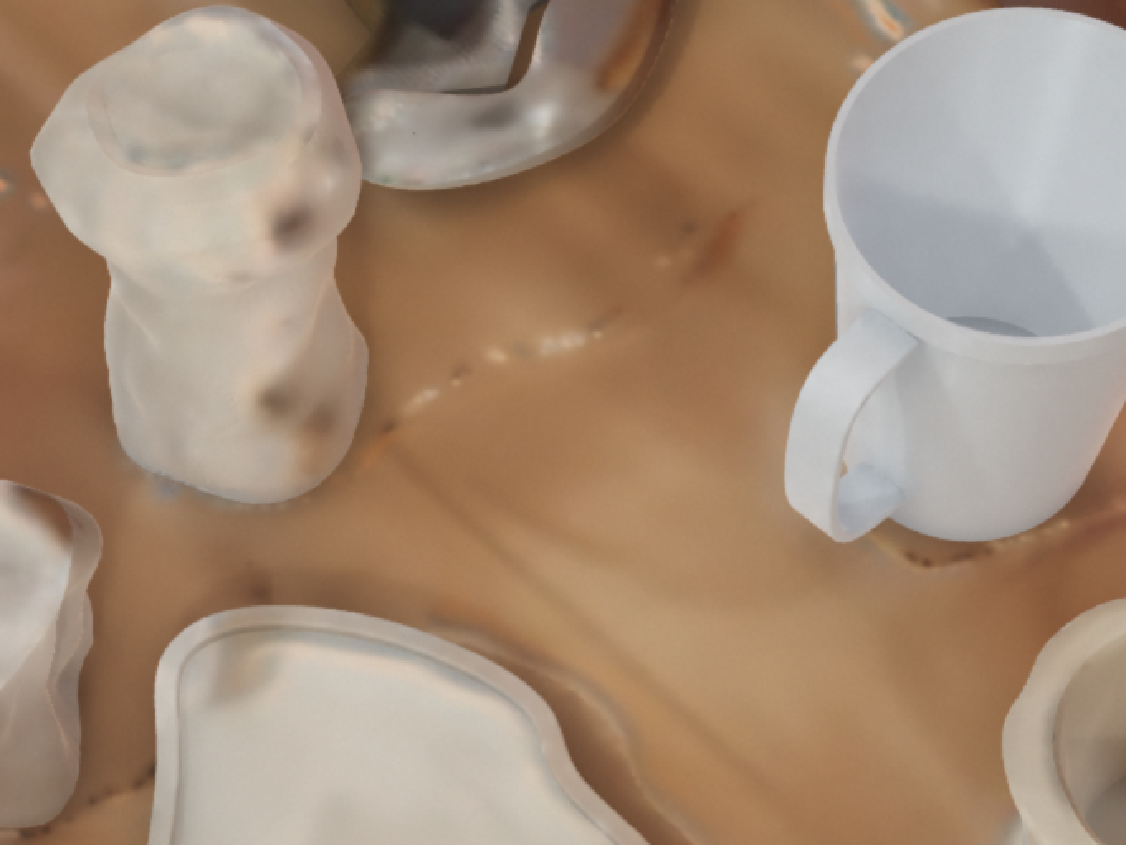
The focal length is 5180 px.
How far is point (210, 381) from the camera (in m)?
1.12
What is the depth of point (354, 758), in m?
1.10
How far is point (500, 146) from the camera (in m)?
1.19
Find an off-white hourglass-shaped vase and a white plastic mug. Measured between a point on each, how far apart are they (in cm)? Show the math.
Off-white hourglass-shaped vase: pixel (169, 189), depth ≈ 106.6 cm
White plastic mug: pixel (1039, 209), depth ≈ 114.4 cm
Difference across the image ≈ 18.2 cm
Depth difference = 114.4 - 106.6 = 7.8 cm
Straight-line distance = √(difference across the image² + depth difference²) = √(18.2² + 7.8²) = 19.8 cm
